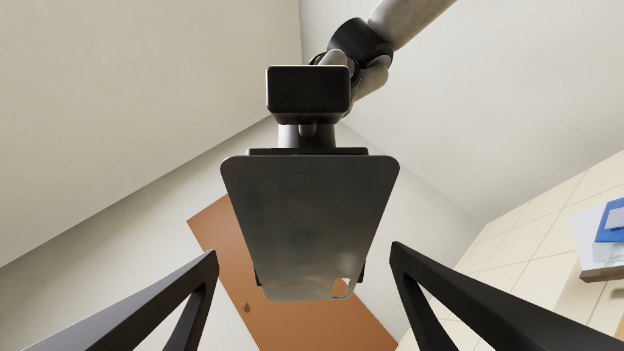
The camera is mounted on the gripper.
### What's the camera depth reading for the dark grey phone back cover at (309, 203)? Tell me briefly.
Around 0.099 m.

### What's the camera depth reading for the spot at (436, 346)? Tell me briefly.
Around 0.081 m.

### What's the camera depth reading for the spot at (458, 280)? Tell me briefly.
Around 0.068 m.

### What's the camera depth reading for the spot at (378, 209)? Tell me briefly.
Around 0.103 m.

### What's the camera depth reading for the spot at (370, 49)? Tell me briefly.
Around 0.224 m.

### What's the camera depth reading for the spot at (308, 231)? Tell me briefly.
Around 0.114 m.

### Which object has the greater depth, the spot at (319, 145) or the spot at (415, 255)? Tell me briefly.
It would be the spot at (319, 145).

